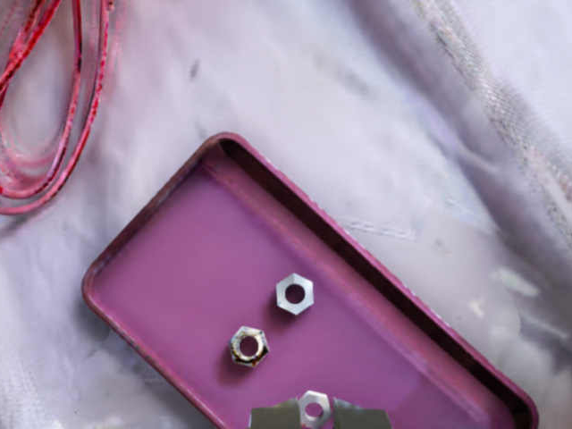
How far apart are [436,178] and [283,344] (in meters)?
0.09

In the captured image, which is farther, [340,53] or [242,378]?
[340,53]

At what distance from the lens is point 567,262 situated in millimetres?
257

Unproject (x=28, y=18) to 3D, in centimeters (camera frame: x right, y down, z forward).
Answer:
(-9.6, -7.3, 27.5)

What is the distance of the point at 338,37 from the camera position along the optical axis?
0.948 ft

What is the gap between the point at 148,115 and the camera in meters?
0.29

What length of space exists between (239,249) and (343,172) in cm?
5.0

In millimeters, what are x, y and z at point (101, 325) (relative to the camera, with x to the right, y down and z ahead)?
(-68, 41, 275)

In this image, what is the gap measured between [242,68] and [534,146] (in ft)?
0.38

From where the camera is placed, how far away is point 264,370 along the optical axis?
0.27 meters

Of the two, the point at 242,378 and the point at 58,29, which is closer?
the point at 242,378

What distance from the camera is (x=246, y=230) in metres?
0.27

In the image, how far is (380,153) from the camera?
281 millimetres

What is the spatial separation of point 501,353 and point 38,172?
187 mm

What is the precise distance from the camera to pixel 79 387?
0.27 meters

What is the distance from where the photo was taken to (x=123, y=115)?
0.29 metres

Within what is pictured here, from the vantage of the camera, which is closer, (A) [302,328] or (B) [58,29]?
(A) [302,328]
